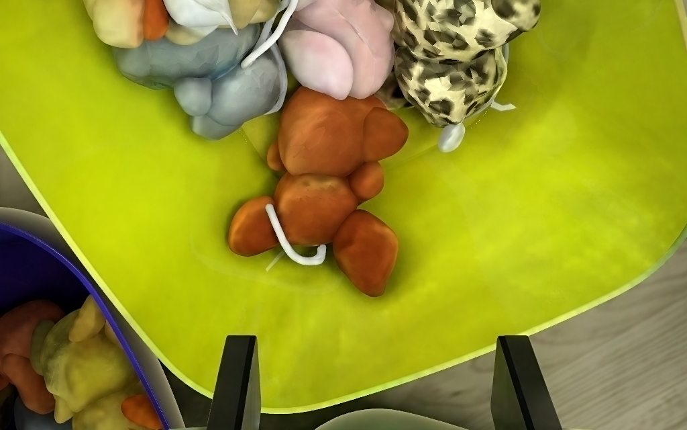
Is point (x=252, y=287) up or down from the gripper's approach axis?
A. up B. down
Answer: B.
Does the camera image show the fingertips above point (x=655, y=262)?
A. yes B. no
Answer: B.
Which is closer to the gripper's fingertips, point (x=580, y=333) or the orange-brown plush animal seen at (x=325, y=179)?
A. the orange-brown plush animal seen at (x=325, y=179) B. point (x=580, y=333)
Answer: A.
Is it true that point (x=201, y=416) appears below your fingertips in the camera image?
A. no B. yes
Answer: B.
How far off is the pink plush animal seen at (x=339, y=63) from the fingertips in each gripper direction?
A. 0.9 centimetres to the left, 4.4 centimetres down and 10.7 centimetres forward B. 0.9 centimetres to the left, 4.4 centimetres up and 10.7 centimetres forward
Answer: B.
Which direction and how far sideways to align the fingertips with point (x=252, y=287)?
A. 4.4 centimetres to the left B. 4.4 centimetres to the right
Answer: A.
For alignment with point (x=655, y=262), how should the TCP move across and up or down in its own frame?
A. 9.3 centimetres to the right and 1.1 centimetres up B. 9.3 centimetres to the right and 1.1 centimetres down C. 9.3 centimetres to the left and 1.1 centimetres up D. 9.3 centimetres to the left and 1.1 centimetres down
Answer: B.
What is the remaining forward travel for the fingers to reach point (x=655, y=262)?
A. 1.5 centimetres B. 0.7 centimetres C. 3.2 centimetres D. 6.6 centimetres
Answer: D.
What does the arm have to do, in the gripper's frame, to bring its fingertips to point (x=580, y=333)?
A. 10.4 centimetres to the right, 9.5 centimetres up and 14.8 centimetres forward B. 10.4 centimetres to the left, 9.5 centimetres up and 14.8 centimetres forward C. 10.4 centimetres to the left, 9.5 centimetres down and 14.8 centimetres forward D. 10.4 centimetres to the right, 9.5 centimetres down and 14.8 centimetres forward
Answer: D.
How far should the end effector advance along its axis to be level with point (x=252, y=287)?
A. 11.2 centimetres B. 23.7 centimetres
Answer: A.
